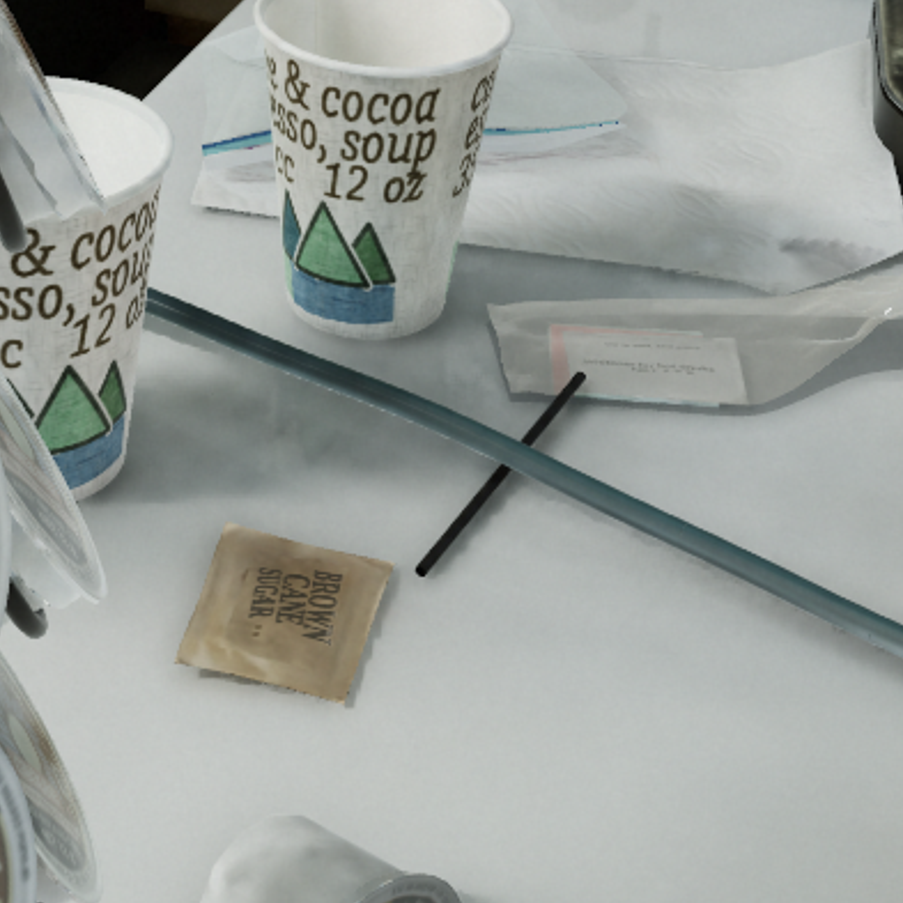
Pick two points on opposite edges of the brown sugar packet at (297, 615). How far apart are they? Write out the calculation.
True size: about 5.0 cm
Edge pixels: (202, 592), (369, 633)
Size in pixels = sqrt((369 - 202)^2 + (633 - 592)^2) = 172 px
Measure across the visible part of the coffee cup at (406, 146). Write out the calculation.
True size: about 7.2 cm
Edge pixels: (276, 162), (481, 137)
Size in pixels = sqrt((481 - 276)^2 + (162 - 137)^2) = 207 px
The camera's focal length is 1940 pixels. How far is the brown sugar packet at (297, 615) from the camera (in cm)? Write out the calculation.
Distance = focal length * true size / size in pixels = 1940 * 5.0 / 172 = 56.4 cm
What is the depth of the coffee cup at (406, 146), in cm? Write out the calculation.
Distance = focal length * true size / size in pixels = 1940 * 7.2 / 207 = 67.5 cm
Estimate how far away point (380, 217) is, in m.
0.661
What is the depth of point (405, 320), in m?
0.693
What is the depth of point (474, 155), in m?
0.671
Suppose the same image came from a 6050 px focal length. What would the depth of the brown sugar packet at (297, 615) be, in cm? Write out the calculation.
Distance = focal length * true size / size in pixels = 6050 * 5.0 / 172 = 175.9 cm
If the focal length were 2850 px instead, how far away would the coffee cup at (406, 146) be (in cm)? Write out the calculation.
Distance = focal length * true size / size in pixels = 2850 * 7.2 / 207 = 99.1 cm
